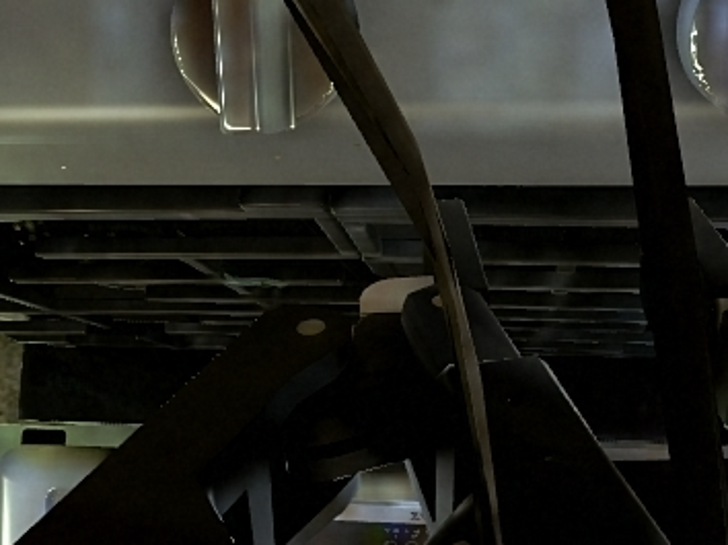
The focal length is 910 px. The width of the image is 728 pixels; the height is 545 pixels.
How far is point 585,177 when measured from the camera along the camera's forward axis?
0.277 m

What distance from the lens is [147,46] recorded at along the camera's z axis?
0.251 metres

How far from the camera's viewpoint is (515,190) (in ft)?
0.993

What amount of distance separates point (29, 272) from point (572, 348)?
383 millimetres

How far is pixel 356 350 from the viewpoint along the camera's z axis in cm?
12.1

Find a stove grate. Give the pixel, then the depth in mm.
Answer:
(83, 204), 326 mm

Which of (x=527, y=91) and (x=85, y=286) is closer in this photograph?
(x=527, y=91)

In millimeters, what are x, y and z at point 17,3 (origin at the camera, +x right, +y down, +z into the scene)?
(-92, -72, 253)

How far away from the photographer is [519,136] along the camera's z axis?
24.6cm

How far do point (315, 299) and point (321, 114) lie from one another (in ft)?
0.813

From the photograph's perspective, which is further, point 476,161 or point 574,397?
point 574,397

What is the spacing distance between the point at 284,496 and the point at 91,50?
170mm

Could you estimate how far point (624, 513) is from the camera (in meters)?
0.080

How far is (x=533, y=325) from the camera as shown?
55.6cm

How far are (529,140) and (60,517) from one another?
0.185m

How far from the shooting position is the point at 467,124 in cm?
24.4

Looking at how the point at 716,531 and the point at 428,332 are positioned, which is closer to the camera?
the point at 716,531

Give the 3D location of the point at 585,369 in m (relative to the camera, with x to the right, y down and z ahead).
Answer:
(0.185, 0.081, 0.751)
